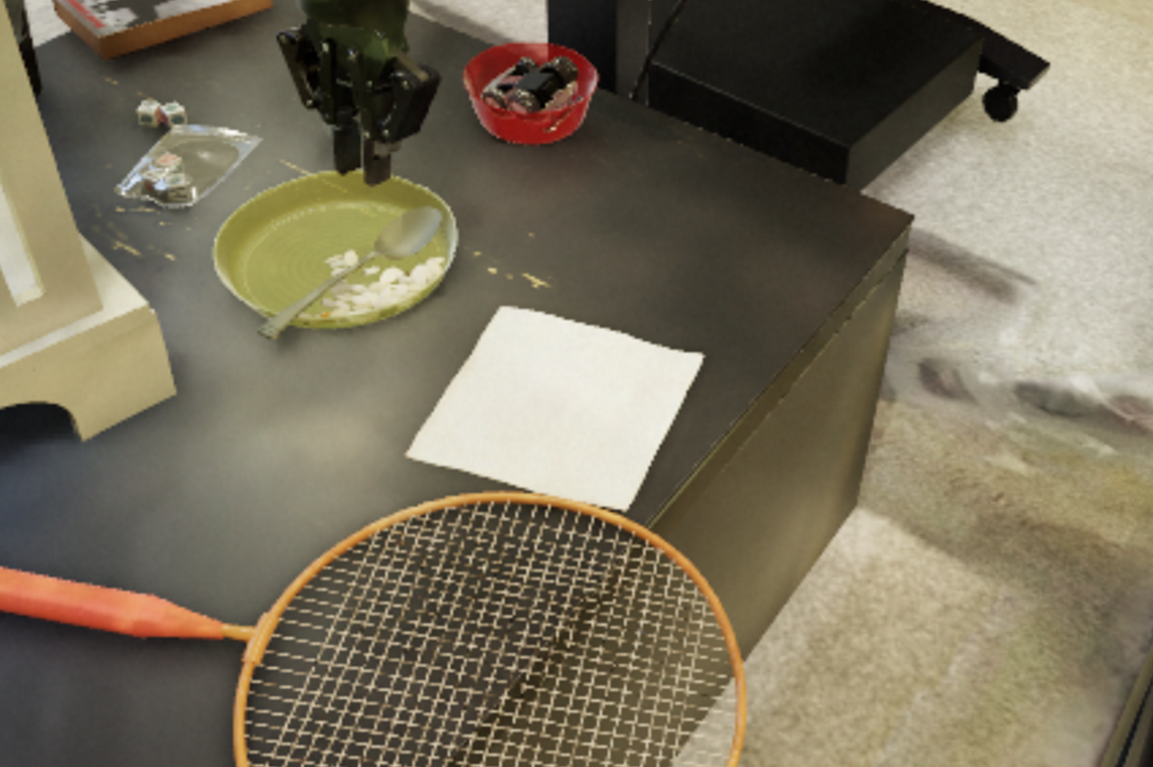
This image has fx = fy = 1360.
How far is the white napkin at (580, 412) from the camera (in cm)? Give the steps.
Actual span ≈ 16.4 cm
Edge pixels: (455, 379), (664, 435)
Apparent span = √((664 − 455)² + (435 − 379)²) = 216 px
Distance = focal length × actual span ÷ apparent span = 1360 × 16.4 ÷ 216 = 103.3 cm
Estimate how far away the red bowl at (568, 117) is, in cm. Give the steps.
Actual span ≈ 11.3 cm
Edge pixels: (469, 93), (593, 93)
Apparent span = 593 − 469 = 124 px
Distance = focal length × actual span ÷ apparent span = 1360 × 11.3 ÷ 124 = 123.9 cm
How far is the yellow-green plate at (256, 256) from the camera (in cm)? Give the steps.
Actual span ≈ 18.4 cm
Edge pixels: (214, 249), (455, 249)
Apparent span = 455 − 214 = 241 px
Distance = focal length × actual span ÷ apparent span = 1360 × 18.4 ÷ 241 = 103.8 cm
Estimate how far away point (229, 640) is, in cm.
82.7
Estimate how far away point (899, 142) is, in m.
1.83
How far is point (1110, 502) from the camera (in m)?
1.52
